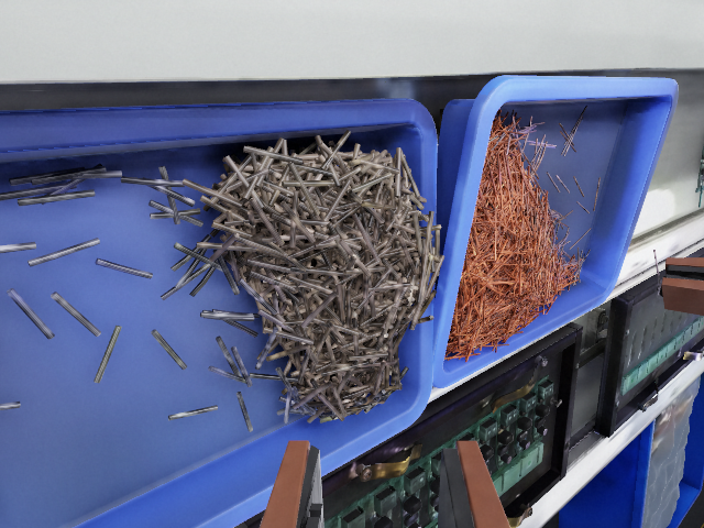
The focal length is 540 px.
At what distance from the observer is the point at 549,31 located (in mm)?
570

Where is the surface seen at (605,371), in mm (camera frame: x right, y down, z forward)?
(280, 118, 590)

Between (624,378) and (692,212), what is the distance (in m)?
0.226

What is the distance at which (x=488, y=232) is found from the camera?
0.310 metres

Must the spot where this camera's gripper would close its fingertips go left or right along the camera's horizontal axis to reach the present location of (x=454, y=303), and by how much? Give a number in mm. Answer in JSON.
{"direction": "right", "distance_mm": 51}

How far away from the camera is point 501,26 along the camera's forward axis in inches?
20.39

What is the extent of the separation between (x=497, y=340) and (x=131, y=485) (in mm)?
228

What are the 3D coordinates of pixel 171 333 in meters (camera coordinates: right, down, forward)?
(-0.077, 0.030, 0.236)

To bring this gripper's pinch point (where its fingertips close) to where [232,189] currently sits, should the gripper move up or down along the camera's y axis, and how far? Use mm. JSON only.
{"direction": "up", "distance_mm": 78}

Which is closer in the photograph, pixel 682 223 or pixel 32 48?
pixel 32 48

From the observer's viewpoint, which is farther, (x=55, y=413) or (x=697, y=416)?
(x=697, y=416)

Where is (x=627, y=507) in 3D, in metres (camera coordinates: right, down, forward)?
(0.540, 0.477, 1.046)

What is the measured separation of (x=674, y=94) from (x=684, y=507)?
1.258 meters

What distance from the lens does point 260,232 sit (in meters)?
0.231

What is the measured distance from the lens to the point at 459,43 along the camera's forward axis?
19.15 inches

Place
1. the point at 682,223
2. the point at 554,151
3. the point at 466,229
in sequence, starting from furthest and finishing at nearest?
1. the point at 682,223
2. the point at 554,151
3. the point at 466,229

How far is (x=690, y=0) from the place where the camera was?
2.536 ft

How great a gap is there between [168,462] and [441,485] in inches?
7.00

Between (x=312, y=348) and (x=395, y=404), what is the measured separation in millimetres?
75

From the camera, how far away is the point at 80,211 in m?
0.202

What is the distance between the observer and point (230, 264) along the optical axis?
24.3cm

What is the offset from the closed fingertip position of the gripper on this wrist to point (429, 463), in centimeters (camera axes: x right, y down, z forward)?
(5.1, 9.9, 28.6)

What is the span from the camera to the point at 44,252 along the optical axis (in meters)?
0.197

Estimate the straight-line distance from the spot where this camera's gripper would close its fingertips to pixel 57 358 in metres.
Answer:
0.150

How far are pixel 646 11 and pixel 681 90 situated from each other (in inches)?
8.96

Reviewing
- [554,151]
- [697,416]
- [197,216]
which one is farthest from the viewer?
[697,416]

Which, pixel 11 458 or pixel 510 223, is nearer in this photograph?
pixel 11 458
